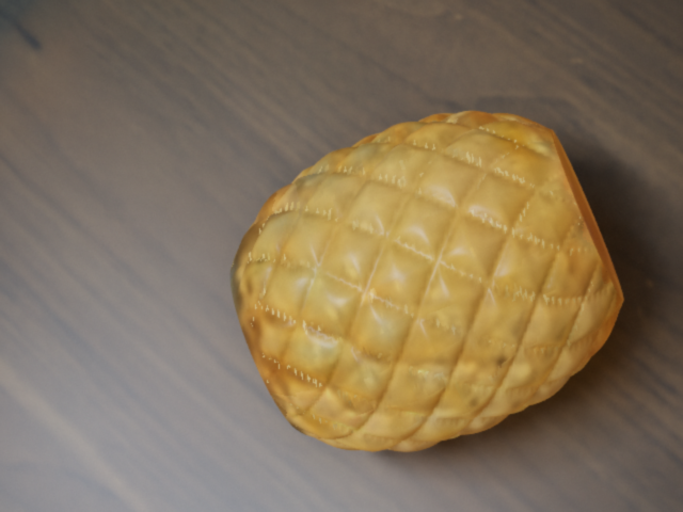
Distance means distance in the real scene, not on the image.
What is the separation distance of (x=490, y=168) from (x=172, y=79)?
0.480 feet

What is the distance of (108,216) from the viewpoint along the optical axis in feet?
2.298

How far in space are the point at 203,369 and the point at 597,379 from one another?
0.117m

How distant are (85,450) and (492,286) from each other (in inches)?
6.22

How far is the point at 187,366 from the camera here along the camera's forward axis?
26.90 inches

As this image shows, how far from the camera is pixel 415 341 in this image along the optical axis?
590 millimetres

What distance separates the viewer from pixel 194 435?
677 mm

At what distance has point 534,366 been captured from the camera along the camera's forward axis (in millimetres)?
599

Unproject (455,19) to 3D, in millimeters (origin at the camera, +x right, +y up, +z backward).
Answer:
(34, 71, -692)

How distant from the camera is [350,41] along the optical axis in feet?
2.287

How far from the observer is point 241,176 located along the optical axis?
2.277ft

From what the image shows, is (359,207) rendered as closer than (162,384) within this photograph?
Yes

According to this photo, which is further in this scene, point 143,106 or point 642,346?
point 143,106

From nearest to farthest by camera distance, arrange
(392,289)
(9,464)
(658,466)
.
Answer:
1. (392,289)
2. (658,466)
3. (9,464)

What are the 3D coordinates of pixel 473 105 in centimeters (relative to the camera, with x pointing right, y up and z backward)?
(3.9, 4.5, -68.4)

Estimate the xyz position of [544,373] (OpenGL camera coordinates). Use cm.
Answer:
(5.3, -3.1, -60.3)

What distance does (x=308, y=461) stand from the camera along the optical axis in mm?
668

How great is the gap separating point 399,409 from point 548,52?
13.7 cm

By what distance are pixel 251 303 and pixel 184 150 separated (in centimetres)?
10.4

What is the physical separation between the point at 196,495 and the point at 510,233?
0.466 ft

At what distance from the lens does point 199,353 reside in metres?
0.683

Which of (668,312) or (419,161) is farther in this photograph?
(668,312)

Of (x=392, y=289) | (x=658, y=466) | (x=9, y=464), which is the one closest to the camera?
(x=392, y=289)
